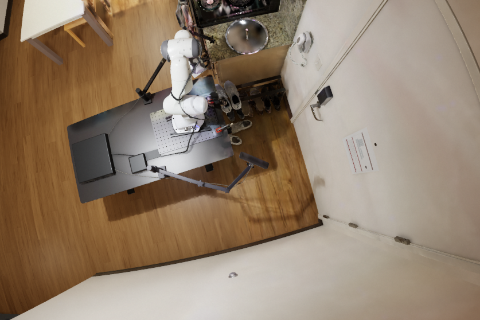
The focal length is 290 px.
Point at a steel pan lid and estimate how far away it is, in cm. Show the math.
Pixel: (254, 40)
Edges: (224, 36), (268, 36)
Size in the image = 268 - 224 = 44 px
Physical size ≈ 31.7 cm
Depth = focal length × physical size / size in the image = 290 × 31.7 / 44 = 208.9 cm
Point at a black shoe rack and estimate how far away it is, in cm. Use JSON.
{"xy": [256, 82], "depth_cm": 257.0}
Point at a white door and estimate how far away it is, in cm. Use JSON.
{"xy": [406, 122], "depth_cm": 95.8}
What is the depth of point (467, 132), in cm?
65.0
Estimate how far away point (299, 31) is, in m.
1.855
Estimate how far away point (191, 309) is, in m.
1.272
